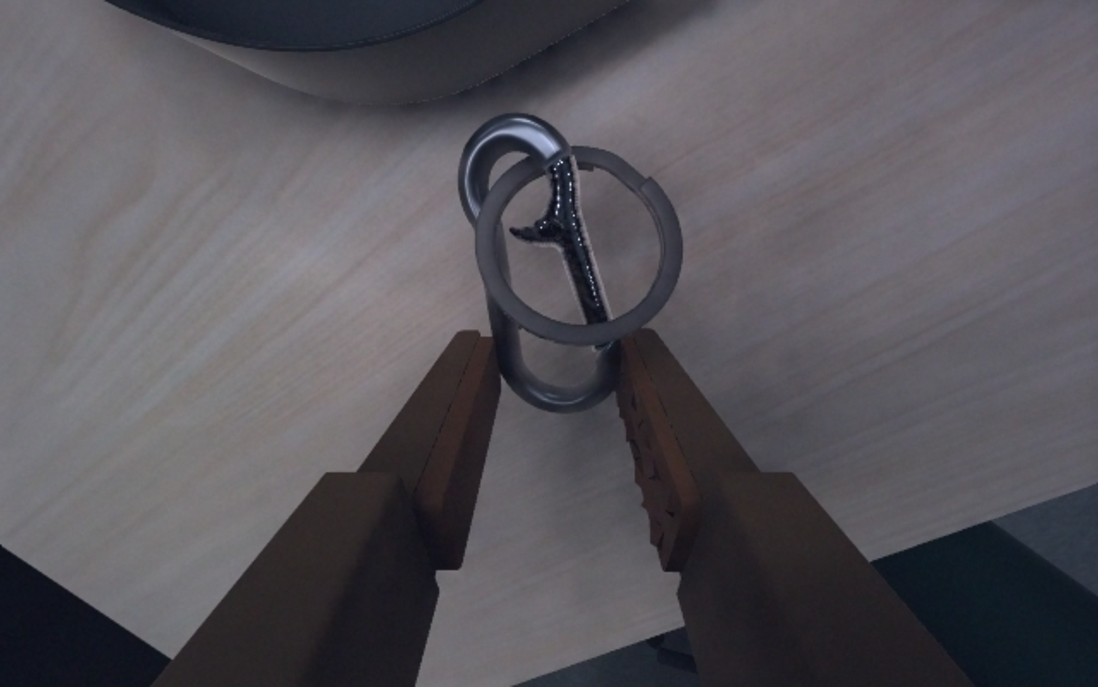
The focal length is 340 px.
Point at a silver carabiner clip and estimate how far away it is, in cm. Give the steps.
Position in the image: (563, 208)
Endpoints: (549, 123), (611, 393)
Apparent span = sqrt((611 - 549)^2 + (393 - 123)^2) = 277 px
Real span ≈ 4.1 cm
Distance from the camera = focal length * real span / apparent span = 340 * 4.1 / 277 = 5.0 cm
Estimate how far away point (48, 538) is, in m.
0.15
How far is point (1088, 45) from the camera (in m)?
0.07
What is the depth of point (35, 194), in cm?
9.8
